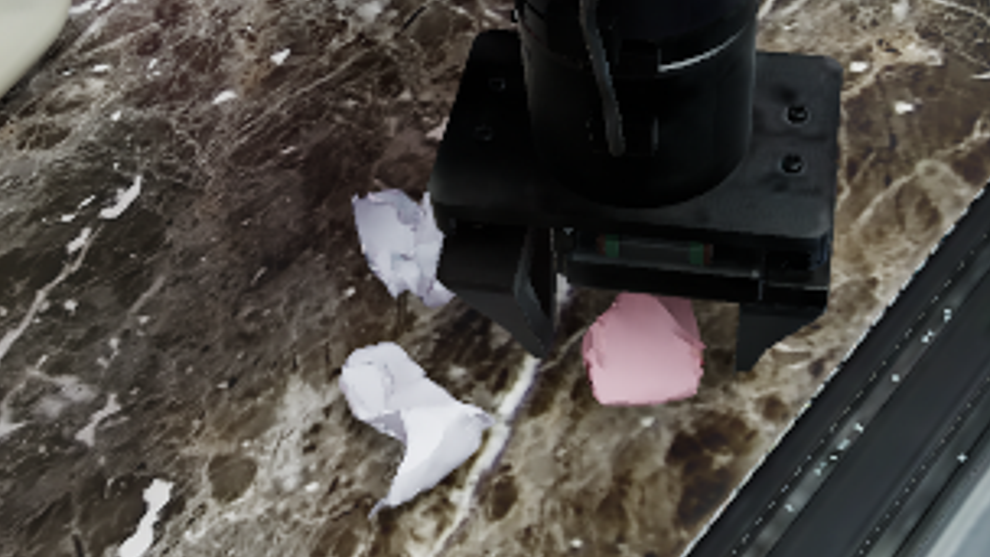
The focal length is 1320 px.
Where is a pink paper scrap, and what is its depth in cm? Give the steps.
Position in the image: (623, 340)
Edges: (582, 350), (703, 350)
Size in the image = 703 − 582 = 121 px
True size ≈ 3.9 cm
Distance from the camera = focal length × true size / size in the image = 1320 × 3.9 / 121 = 42.5 cm
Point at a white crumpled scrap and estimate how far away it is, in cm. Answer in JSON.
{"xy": [451, 438], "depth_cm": 39.3}
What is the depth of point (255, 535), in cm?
40.1
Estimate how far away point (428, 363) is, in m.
0.435
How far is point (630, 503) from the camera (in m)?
0.404
